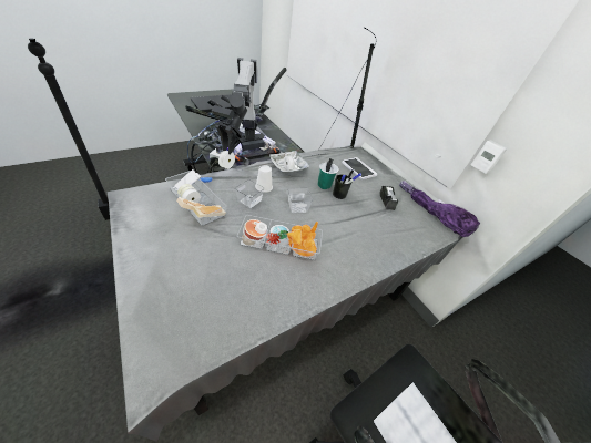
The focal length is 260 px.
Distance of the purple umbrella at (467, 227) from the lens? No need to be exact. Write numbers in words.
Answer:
One hundred twenty-three centimetres.
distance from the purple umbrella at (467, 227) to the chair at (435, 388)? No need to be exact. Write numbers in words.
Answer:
Seventy centimetres.
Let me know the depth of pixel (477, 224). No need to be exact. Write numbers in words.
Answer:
One hundred twenty-two centimetres.
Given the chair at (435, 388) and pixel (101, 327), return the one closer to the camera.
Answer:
The chair at (435, 388).
